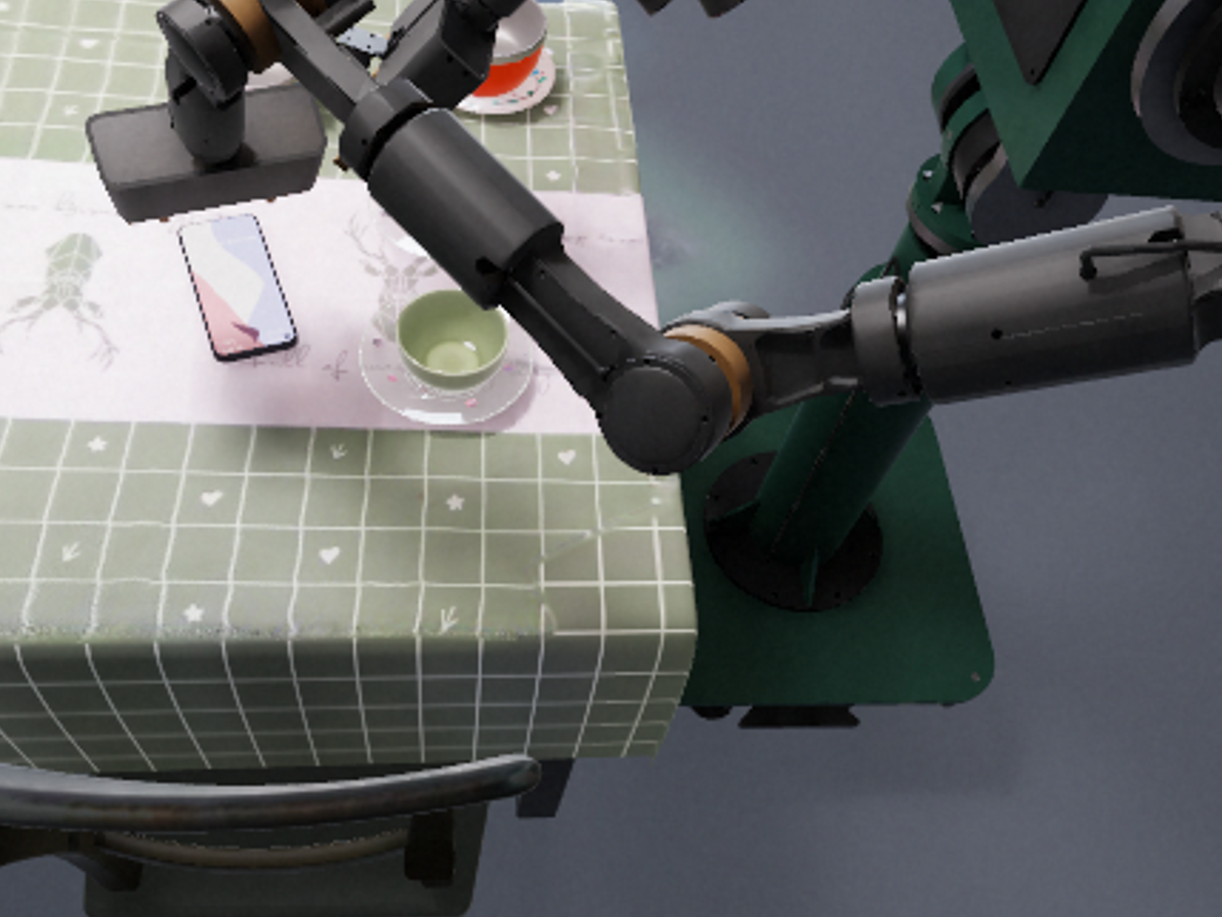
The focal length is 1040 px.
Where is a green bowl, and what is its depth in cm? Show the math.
Position in the image: (468, 354)
Endpoints: (396, 340), (509, 340)
Size in pixels = 509 - 396 = 113 px
Real size ≈ 9.3 cm
Distance = focal length · real size / size in pixels = 1040 · 9.3 / 113 = 85.6 cm
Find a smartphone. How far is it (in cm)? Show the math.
Position in the image: (226, 286)
Endpoints: (197, 299), (276, 275)
Size in pixels = √((276 - 197)² + (299 - 275)²) = 83 px
Real size ≈ 6.9 cm
Distance = focal length · real size / size in pixels = 1040 · 6.9 / 83 = 86.5 cm
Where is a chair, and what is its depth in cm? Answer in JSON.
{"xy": [289, 832], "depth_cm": 96.8}
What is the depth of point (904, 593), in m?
1.408
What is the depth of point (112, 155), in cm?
65.1
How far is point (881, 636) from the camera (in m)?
1.370
